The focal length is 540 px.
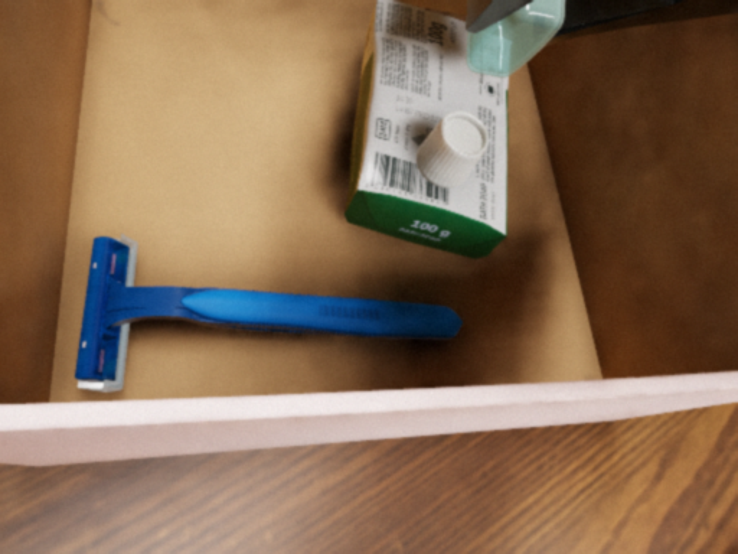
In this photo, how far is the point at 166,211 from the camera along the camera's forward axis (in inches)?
6.73

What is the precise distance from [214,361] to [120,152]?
0.075m

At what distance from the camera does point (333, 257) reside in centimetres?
18.2

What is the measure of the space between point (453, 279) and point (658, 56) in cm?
9.8

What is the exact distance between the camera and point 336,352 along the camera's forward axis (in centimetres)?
17.1

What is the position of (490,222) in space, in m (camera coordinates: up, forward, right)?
(0.018, 0.175, 0.040)

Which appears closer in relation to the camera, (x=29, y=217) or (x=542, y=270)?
(x=29, y=217)

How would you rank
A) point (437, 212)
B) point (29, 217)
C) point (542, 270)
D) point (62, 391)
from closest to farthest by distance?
point (29, 217) → point (62, 391) → point (437, 212) → point (542, 270)

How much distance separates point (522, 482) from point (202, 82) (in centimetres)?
17.6

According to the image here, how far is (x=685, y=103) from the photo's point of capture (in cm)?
16.6

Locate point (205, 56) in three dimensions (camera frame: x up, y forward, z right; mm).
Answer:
(80, 196, -60)

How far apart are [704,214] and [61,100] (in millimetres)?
188

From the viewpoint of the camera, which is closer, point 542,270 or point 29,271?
point 29,271

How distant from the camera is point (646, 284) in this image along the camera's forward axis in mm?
178

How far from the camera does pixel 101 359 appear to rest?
0.472 ft

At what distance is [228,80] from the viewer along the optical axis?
195mm

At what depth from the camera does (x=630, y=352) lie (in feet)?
0.605
